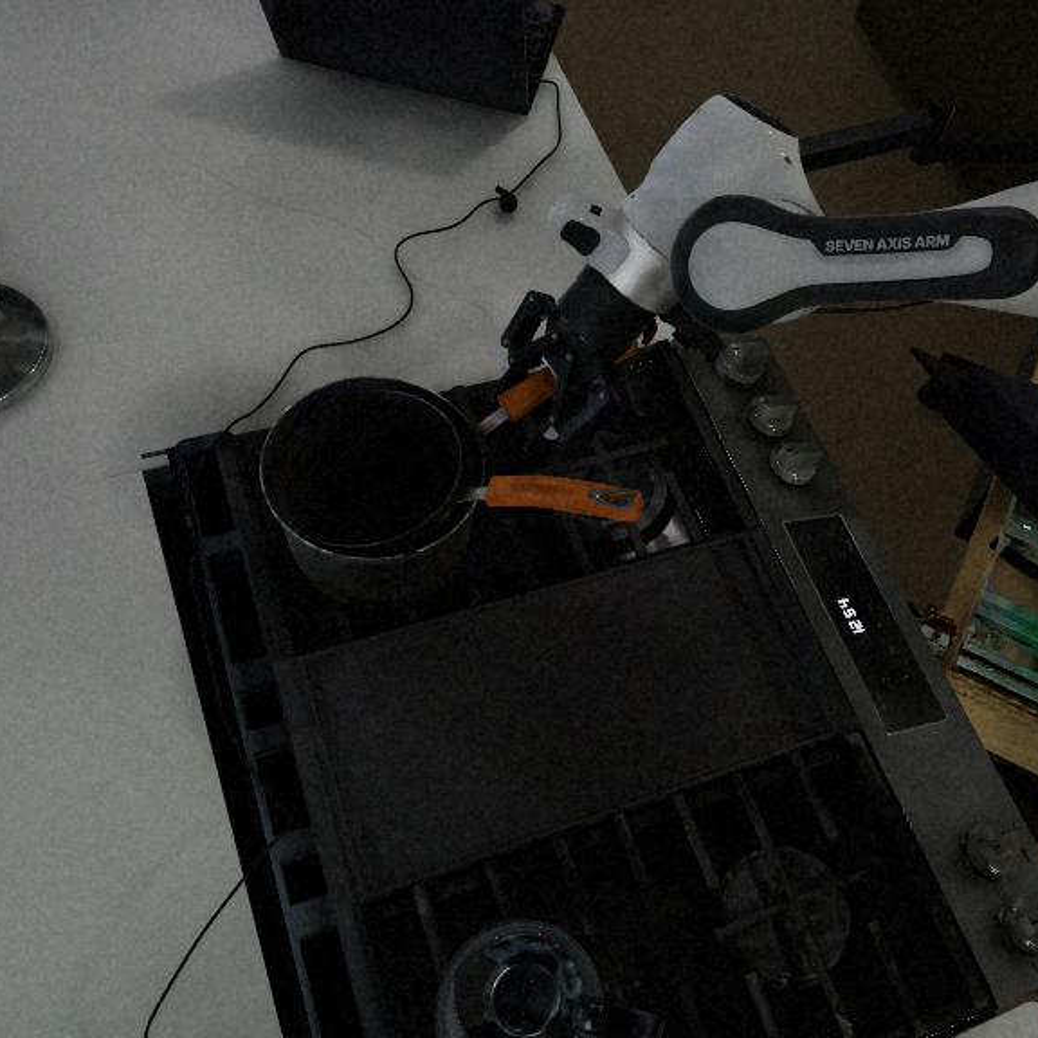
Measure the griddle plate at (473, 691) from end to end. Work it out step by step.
Real size ≈ 49.4 cm
Edge pixels: (304, 787), (818, 644)
Size in pixels = √((818 − 304)² + (787 − 644)²) = 534 px
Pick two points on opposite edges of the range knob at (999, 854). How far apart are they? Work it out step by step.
Real size ≈ 5.1 cm
Edge pixels: (999, 825), (999, 878)
Size in pixels = 878 − 825 = 53 px
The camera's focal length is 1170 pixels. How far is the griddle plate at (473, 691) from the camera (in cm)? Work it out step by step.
Depth = focal length × real size ÷ size in pixels = 1170 × 49.4 ÷ 534 = 108.2 cm
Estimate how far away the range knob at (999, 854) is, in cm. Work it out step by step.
Depth = focal length × real size ÷ size in pixels = 1170 × 5.1 ÷ 53 = 112.6 cm
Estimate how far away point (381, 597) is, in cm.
105.8
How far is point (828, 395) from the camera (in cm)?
251.6
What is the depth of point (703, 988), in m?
1.014
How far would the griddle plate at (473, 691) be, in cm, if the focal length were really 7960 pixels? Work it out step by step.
Depth = focal length × real size ÷ size in pixels = 7960 × 49.4 ÷ 534 = 736.4 cm
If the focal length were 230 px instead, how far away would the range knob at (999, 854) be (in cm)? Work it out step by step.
Depth = focal length × real size ÷ size in pixels = 230 × 5.1 ÷ 53 = 22.1 cm
